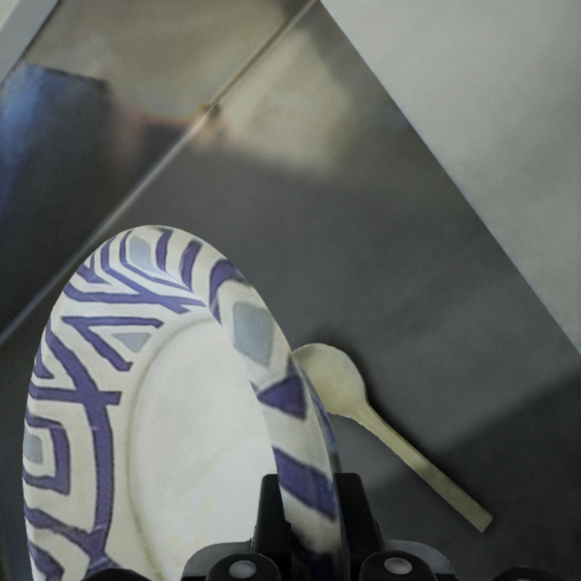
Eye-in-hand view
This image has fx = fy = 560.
How much more forward travel do the fingers need to be level with the spoon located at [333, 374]?
A. 15 centimetres
B. 22 centimetres
C. 33 centimetres
-> B
I need to center on the spoon. Shift left or right?
A. right
B. left
-> A
